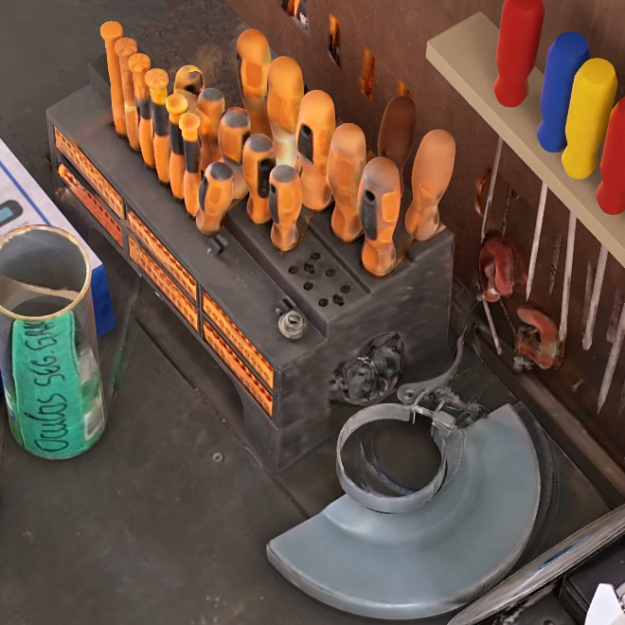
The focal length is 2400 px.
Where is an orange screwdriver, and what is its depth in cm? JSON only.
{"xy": [288, 202], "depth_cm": 147.1}
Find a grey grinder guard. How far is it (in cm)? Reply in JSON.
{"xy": [322, 559], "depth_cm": 154.7}
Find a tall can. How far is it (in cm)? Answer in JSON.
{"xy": [42, 387], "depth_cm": 153.3}
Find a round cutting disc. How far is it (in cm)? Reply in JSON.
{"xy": [539, 566], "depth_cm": 148.8}
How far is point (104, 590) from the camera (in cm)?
156.0
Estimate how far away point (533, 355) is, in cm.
159.2
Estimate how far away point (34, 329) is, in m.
1.470
